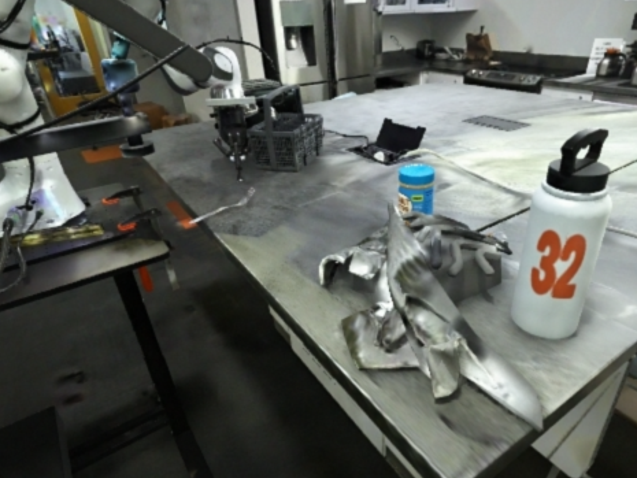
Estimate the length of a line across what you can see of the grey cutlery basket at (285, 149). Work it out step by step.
Real span ≈ 25.1 cm
Edge pixels: (285, 86), (285, 172)
Apparent span = 172 - 86 = 86 px
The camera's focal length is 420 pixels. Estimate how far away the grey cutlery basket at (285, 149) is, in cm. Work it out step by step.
Distance from the camera = focal length * real span / apparent span = 420 * 25.1 / 86 = 122.6 cm
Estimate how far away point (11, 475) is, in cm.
122.8
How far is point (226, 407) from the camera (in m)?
1.691
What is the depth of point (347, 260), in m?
0.703
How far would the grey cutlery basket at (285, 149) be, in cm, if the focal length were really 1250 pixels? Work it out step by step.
Distance from the camera = focal length * real span / apparent span = 1250 * 25.1 / 86 = 364.8 cm
